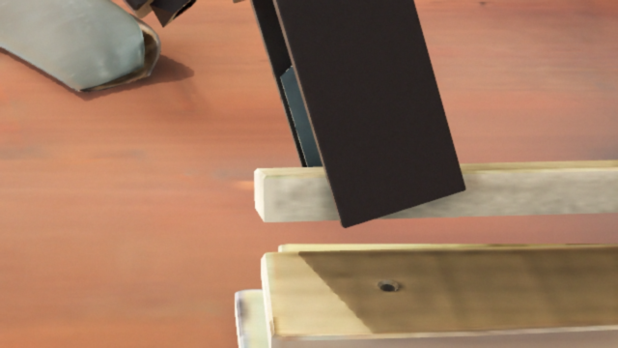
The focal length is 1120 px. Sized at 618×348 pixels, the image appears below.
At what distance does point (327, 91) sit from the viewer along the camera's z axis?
0.256 metres

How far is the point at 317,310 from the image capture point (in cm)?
28.3

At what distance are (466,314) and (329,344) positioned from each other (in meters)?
0.037

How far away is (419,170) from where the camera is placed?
261 mm

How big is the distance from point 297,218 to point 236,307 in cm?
6.9

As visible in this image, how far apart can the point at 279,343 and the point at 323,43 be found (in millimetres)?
74

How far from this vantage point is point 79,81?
0.506 m

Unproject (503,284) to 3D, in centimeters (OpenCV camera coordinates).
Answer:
(5.2, 2.9, 29.8)

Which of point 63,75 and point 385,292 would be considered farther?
point 63,75

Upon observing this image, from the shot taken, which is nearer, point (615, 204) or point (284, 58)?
point (615, 204)

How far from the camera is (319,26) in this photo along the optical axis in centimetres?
25.4

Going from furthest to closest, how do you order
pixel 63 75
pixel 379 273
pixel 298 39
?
pixel 63 75 > pixel 379 273 > pixel 298 39

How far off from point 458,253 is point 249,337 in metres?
0.062

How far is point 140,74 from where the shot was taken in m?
0.519

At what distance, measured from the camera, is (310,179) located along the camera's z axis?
0.265m

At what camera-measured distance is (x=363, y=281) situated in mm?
296

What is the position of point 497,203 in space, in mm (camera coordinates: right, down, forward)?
(45, 7, 270)

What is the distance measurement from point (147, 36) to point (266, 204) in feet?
0.965

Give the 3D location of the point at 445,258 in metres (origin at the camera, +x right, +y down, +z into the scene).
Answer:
(0.038, 0.023, 0.309)

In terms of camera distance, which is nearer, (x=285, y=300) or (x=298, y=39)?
(x=298, y=39)

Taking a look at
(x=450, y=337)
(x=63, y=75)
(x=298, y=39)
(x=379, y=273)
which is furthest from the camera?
(x=63, y=75)

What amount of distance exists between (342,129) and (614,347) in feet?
0.305

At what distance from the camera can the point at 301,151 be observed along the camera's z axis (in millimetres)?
318
